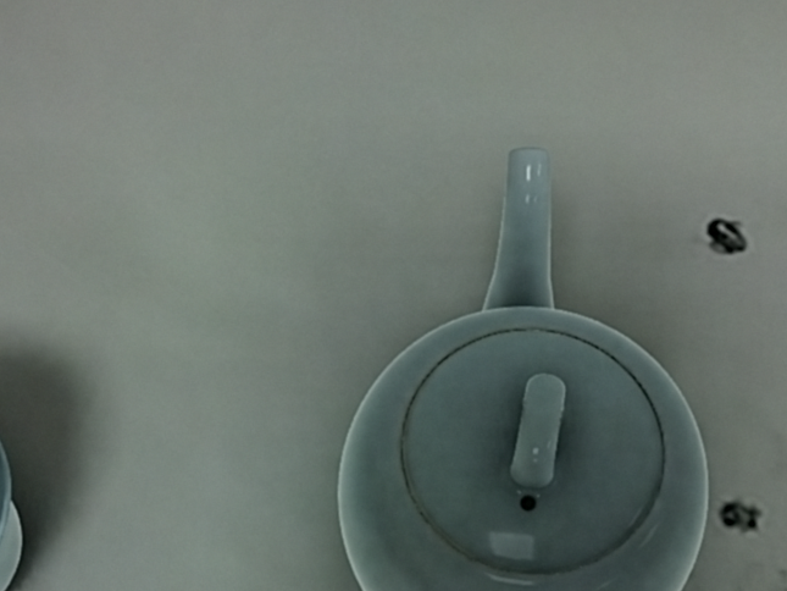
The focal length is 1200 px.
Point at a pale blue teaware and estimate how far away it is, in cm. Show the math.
Pixel: (499, 436)
Edges: (402, 451), (662, 451)
Apparent span = 662 − 402 = 260 px
Real span ≈ 4.6 cm
Distance from the camera = focal length × real span / apparent span = 1200 × 4.6 / 260 = 21.2 cm
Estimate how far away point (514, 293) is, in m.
0.248
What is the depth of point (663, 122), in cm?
33.0
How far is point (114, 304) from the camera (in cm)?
30.9
